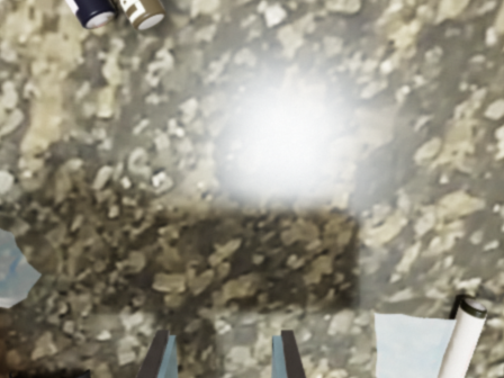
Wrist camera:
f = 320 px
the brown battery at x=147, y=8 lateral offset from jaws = Left: 0.028m.
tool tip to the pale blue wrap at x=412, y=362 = 0.093m.
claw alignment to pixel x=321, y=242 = Right: 0.042m / up: 0.025m.
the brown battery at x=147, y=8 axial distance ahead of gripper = 0.030m.
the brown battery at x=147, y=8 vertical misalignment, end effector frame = Up: 0.123m.
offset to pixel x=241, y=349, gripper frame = Right: 0.005m / down: 0.031m / forward: 0.039m.
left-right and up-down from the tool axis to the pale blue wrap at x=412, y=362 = Right: 0.084m / down: 0.029m.
